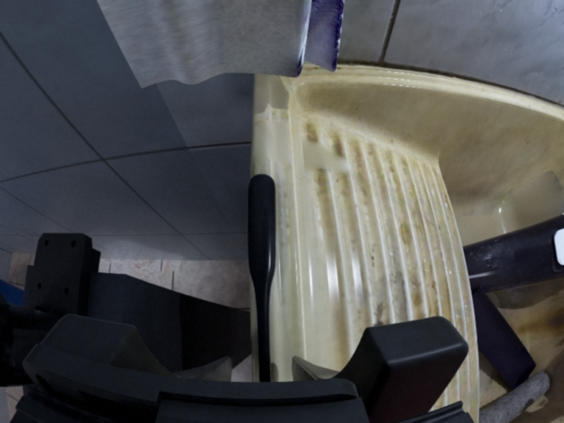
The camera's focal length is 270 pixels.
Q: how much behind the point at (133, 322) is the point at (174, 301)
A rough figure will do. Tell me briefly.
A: by 9 centimetres
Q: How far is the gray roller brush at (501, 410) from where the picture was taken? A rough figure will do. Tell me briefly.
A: It's 24 centimetres away.
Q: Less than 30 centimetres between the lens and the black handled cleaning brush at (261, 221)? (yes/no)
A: Yes
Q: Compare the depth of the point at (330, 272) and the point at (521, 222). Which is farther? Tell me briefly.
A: Farther: the point at (521, 222)
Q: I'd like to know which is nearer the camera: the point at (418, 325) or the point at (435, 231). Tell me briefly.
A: The point at (418, 325), it seems.
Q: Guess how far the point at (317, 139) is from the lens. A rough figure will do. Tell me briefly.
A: 27 centimetres, roughly.
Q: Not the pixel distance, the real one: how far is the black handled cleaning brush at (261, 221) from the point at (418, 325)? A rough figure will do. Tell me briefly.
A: It's about 14 centimetres.
